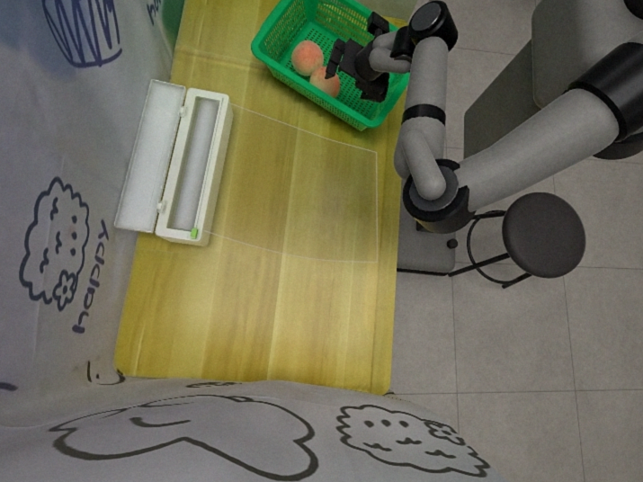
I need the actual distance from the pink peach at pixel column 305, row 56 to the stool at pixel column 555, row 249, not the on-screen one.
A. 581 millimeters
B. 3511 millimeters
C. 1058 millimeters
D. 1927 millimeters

C

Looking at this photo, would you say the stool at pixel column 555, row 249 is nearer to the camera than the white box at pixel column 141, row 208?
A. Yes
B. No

B

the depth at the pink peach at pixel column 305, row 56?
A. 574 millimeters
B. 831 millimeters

B

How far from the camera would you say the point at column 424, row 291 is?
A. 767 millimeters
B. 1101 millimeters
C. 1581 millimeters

C

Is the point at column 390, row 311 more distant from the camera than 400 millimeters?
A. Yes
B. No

A

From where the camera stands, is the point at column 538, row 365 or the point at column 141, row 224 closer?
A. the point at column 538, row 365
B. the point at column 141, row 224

B

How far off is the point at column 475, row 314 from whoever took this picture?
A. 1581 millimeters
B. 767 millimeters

A

